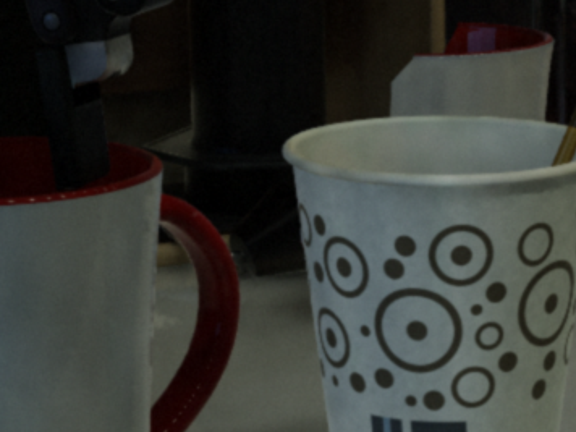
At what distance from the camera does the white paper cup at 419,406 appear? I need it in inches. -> 22.9
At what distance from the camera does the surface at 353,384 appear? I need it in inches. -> 23.2
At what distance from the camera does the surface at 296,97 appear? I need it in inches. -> 39.1
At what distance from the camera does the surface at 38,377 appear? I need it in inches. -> 22.3
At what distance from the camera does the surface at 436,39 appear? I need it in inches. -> 38.9
